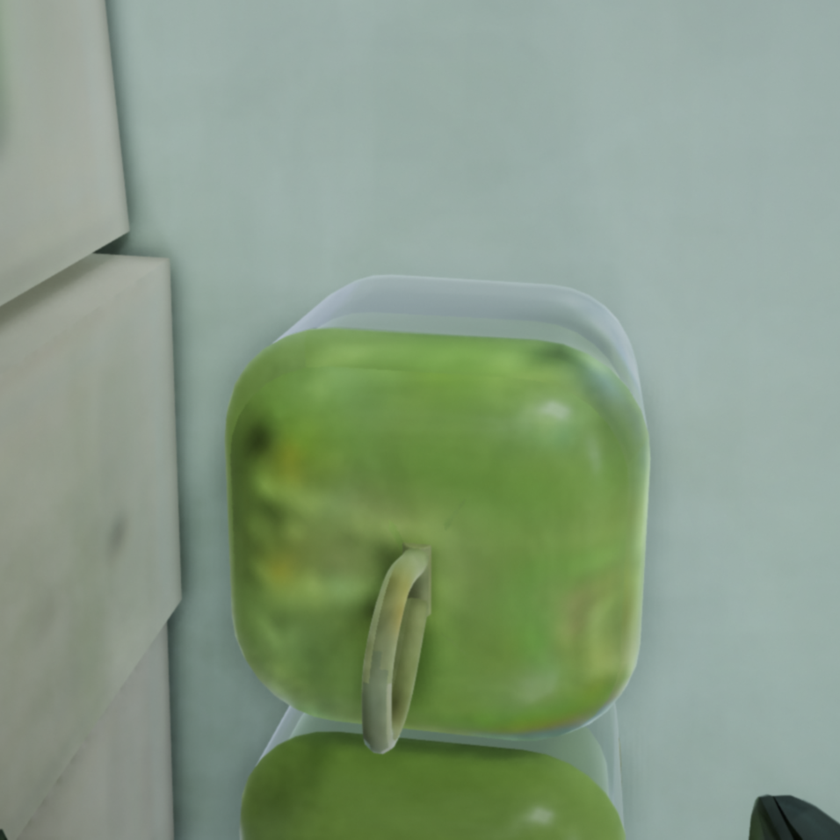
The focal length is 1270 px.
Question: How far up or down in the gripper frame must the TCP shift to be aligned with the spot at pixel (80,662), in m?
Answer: Shift 0.020 metres down.

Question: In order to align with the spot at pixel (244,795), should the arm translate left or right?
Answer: Confirmed: left.

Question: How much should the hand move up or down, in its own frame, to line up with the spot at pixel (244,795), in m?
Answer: Go 0.035 metres down.

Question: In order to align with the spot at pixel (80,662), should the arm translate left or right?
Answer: Confirmed: left.

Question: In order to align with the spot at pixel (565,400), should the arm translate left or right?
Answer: Confirmed: right.

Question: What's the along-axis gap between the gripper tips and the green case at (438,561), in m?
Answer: Estimated 0.041 metres.

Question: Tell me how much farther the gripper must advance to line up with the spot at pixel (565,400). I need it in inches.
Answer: 1.7 inches or so.

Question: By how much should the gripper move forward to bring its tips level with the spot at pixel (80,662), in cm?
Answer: Something like 5.8 centimetres.

